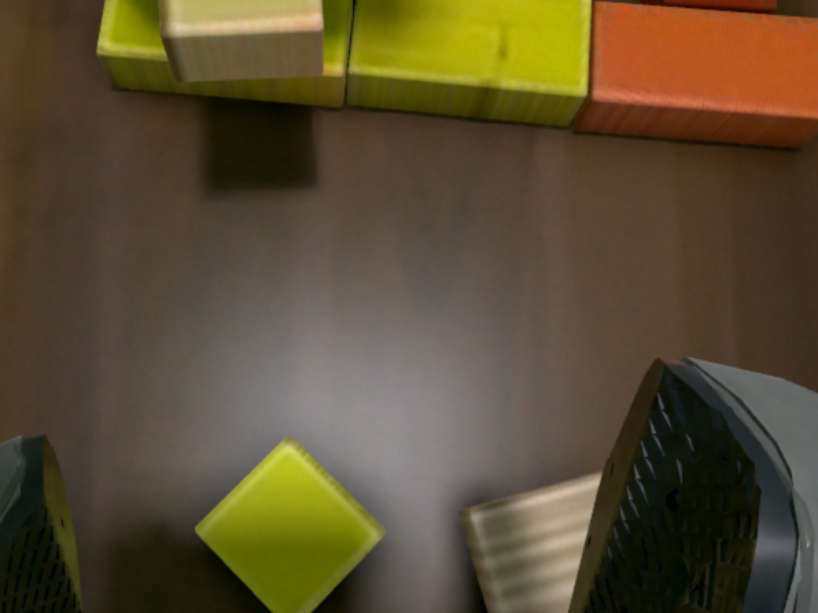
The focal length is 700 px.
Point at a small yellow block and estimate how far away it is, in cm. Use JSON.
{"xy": [305, 527], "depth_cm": 15.2}
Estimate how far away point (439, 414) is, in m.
0.17
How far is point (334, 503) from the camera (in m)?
0.15
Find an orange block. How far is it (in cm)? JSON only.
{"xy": [675, 73], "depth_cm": 17.3}
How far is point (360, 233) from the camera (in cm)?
18.0
